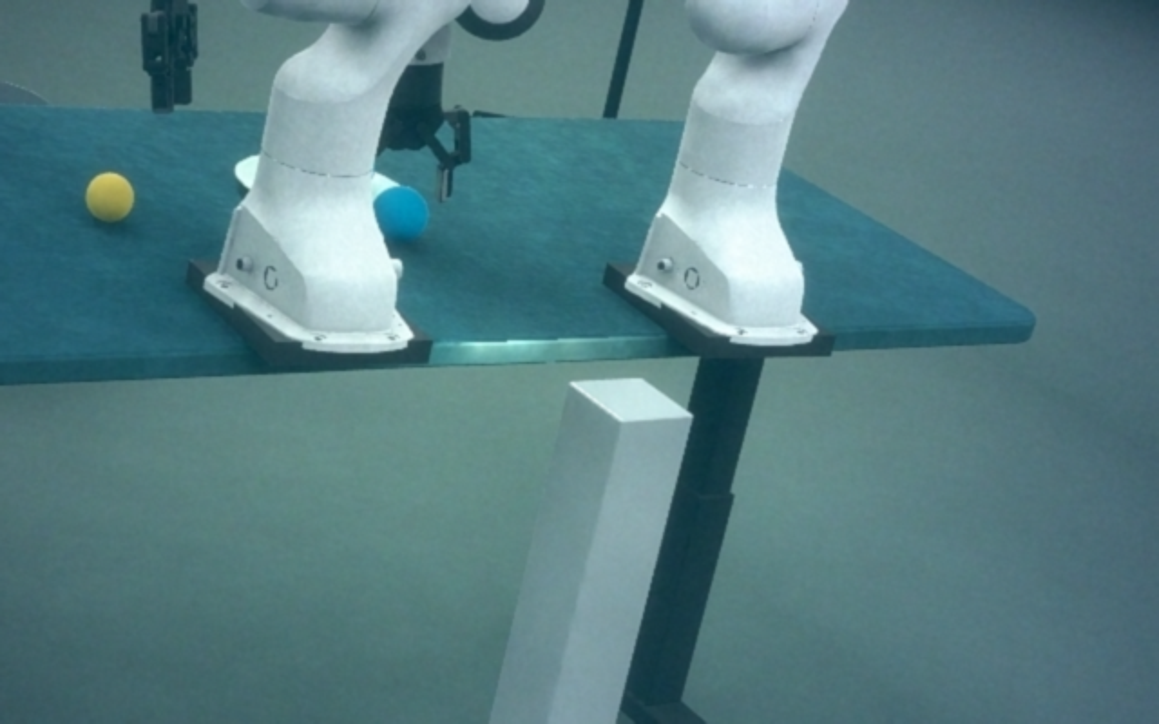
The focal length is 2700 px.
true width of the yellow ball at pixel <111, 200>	0.05 metres.
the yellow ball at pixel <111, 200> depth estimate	2.78 metres.
